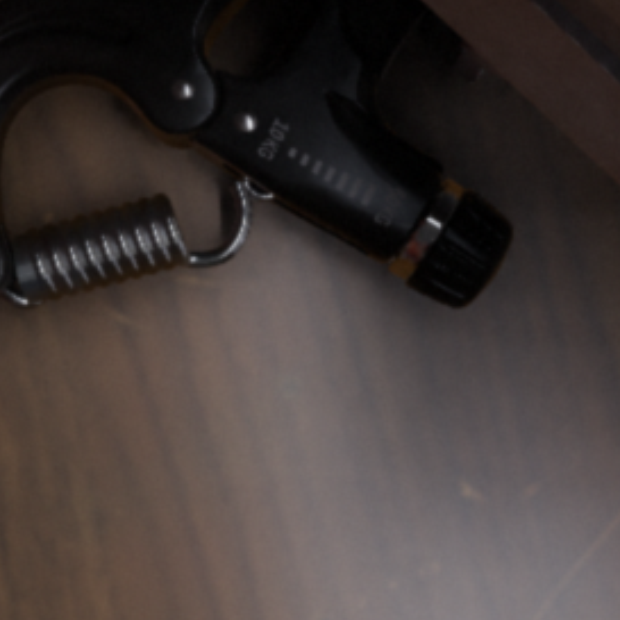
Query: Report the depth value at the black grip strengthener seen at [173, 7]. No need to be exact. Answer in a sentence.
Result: The black grip strengthener seen at [173, 7] appears at a camera distance of 11 in.
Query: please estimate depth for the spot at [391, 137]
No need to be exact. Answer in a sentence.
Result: The distance from the camera to the spot at [391, 137] is 11 in.
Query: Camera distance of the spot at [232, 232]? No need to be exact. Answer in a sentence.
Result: The range from the camera to the spot at [232, 232] is 12 in.
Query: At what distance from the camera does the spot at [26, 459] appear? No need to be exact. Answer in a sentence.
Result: The distance from the camera to the spot at [26, 459] is 12 in.
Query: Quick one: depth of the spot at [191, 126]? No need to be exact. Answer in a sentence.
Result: The distance between the camera and the spot at [191, 126] comes out to 11 in.
